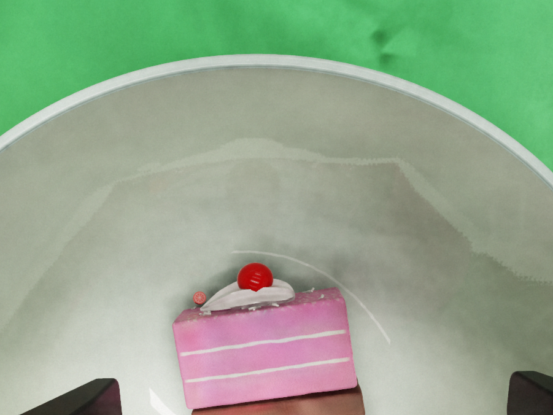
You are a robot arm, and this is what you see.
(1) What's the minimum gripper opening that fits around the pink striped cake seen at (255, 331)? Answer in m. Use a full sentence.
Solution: For the pink striped cake seen at (255, 331), the width is 0.062 m.
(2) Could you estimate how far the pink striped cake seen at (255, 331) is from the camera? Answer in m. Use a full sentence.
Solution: From where the picture was taken, the pink striped cake seen at (255, 331) is about 0.188 m away.
